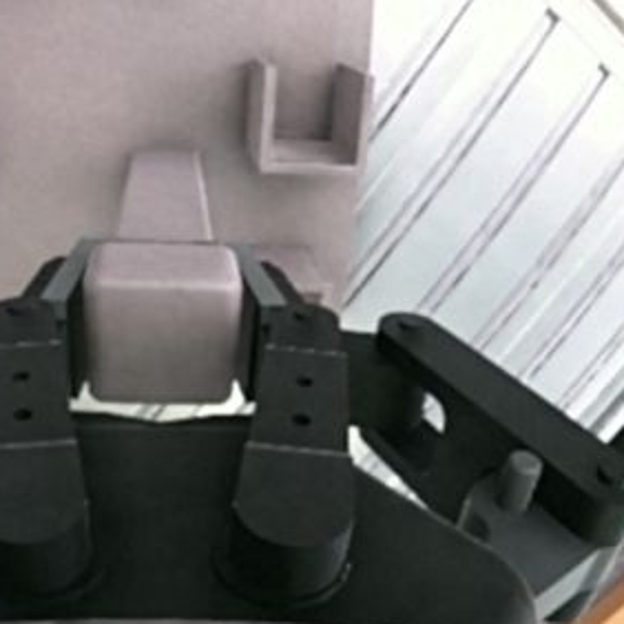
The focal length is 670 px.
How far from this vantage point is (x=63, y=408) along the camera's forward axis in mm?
77

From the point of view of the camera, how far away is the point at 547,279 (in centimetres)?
33.4

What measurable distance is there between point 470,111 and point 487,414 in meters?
0.22

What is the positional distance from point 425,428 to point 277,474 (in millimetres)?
63

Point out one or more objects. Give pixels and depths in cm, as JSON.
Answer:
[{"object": "parts holder", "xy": [78, 12], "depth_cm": 21.0}]

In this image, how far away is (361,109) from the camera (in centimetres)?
21.0

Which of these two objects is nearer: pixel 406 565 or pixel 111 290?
pixel 406 565

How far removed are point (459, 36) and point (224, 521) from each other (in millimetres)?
253

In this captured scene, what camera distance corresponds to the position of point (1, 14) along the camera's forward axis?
0.667 feet

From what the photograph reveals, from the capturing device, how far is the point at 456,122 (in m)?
0.28

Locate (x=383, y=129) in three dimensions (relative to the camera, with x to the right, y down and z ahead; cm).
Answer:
(3.2, -7.8, 28.0)

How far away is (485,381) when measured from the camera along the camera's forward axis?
0.10 m

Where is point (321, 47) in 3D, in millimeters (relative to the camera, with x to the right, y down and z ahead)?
(6, -97, 234)

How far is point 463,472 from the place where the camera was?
0.337 ft

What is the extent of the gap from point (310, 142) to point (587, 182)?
0.511 feet

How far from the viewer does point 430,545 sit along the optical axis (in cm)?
7.3
